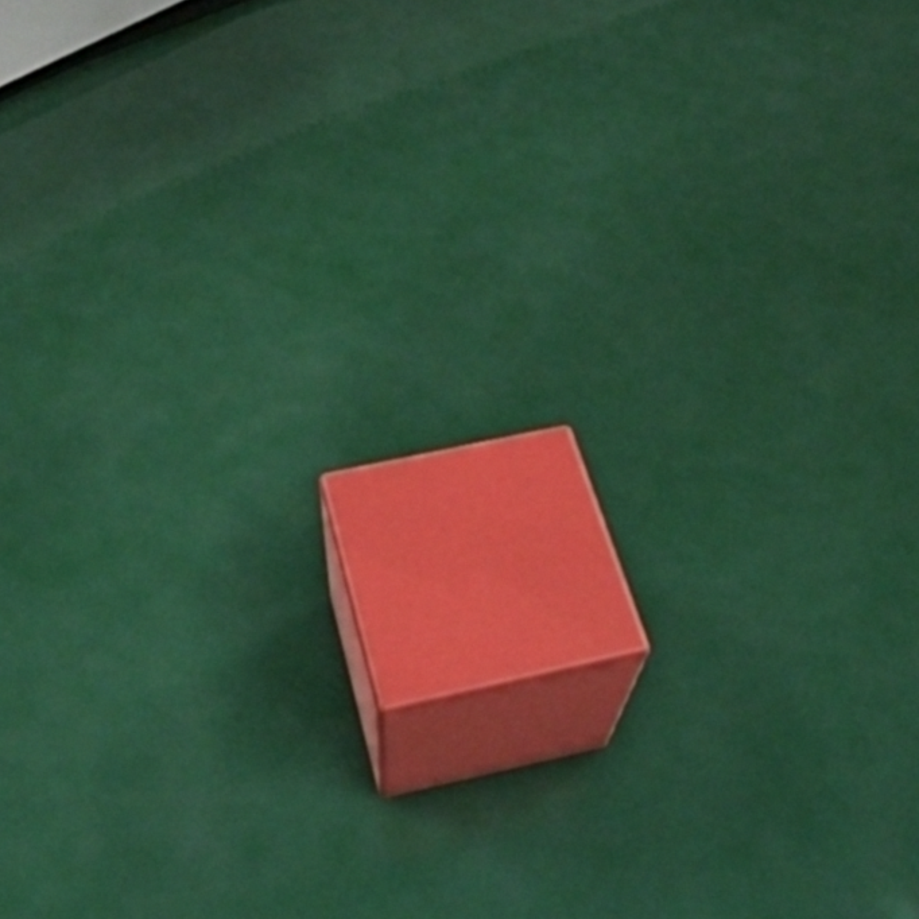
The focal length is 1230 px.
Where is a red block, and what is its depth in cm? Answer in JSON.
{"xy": [549, 636], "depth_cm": 15.4}
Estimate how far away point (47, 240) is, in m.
0.23
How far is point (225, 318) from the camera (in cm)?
22.0
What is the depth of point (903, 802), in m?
0.18
